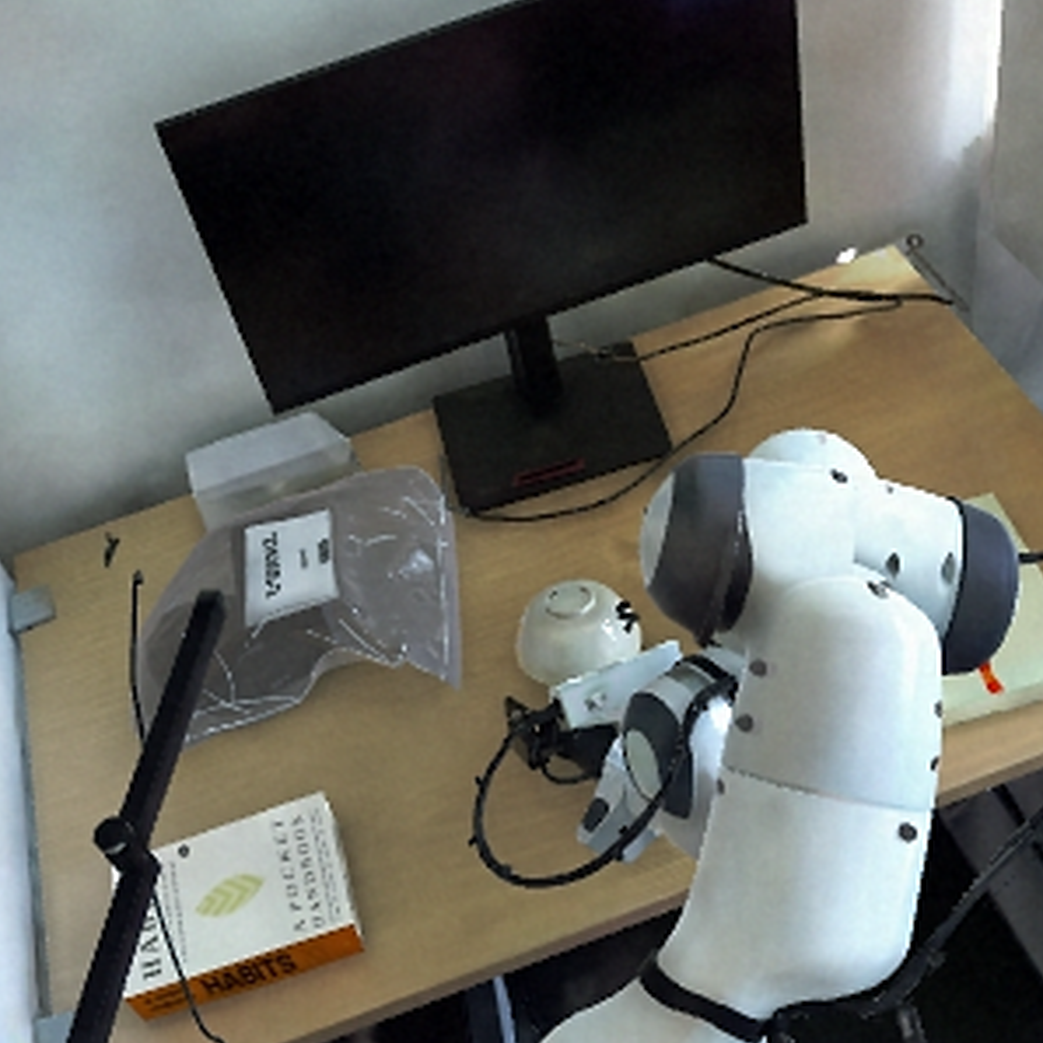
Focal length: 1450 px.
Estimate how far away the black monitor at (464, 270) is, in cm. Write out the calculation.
Physical size: about 61.2 cm
Edge pixels: (245, 345), (804, 154)
Size in the image = sqrt((804 - 245)^2 + (345 - 154)^2) = 591 px
Depth = focal length * physical size / size in the image = 1450 * 61.2 / 591 = 150.2 cm
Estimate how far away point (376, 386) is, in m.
1.832
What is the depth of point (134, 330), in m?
1.673
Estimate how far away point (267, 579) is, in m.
1.538
